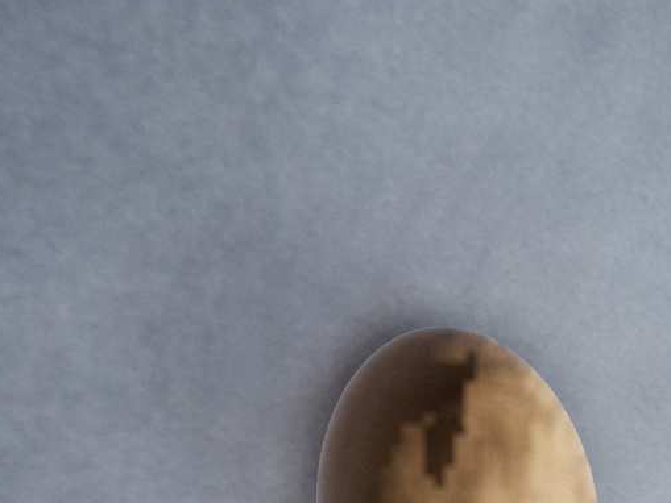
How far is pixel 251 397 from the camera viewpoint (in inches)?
5.86

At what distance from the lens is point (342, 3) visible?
0.15m

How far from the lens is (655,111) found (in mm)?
165

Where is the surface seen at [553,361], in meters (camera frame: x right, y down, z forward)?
(0.041, 0.021, 0.164)

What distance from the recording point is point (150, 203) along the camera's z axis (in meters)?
0.14

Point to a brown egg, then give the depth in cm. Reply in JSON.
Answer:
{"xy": [458, 432], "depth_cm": 11.8}

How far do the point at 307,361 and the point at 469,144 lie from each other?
0.152 ft

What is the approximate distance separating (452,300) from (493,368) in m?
0.03

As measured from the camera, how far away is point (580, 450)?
0.13 m

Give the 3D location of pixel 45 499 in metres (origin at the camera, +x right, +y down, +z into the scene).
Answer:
(-0.046, 0.039, 0.141)

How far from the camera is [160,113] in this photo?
0.14m

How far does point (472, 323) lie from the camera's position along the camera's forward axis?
15.9 cm

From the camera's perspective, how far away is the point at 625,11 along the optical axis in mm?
161

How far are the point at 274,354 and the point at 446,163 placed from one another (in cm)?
4.4

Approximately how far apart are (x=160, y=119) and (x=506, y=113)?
0.191ft

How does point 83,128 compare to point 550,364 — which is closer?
point 83,128
